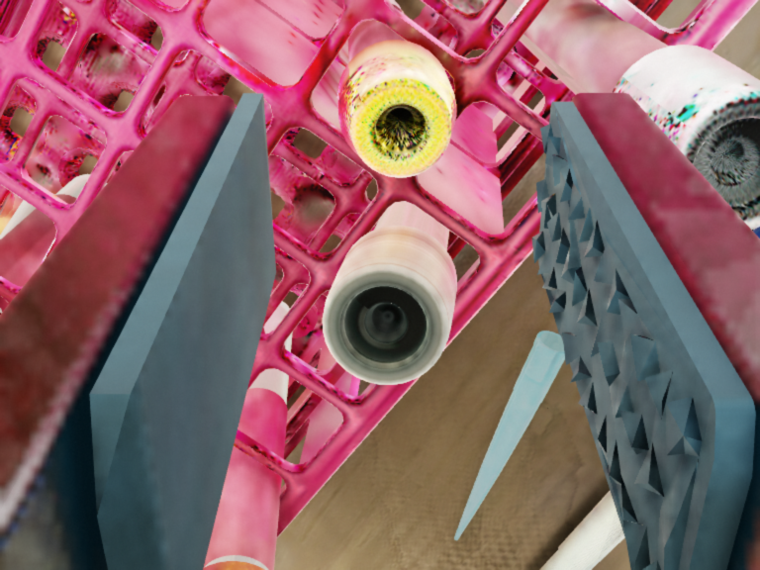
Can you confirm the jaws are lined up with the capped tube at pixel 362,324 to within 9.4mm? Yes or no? no
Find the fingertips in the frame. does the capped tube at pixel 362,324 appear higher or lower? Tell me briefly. In the frame, the capped tube at pixel 362,324 appears lower than the fingertips.
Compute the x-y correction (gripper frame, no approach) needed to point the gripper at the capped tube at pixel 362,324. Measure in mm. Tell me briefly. Move the gripper 5mm left and 20mm down.
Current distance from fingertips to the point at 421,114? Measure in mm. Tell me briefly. Distance is 27mm.
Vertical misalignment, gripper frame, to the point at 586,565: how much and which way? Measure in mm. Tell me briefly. About 142mm down.
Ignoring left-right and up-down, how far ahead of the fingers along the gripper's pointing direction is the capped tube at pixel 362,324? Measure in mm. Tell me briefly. 5mm from the fingertips.
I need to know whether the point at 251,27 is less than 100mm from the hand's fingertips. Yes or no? yes
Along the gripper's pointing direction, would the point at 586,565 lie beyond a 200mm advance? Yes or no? no
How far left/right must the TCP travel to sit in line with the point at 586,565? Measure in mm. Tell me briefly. 51mm right, more or less.
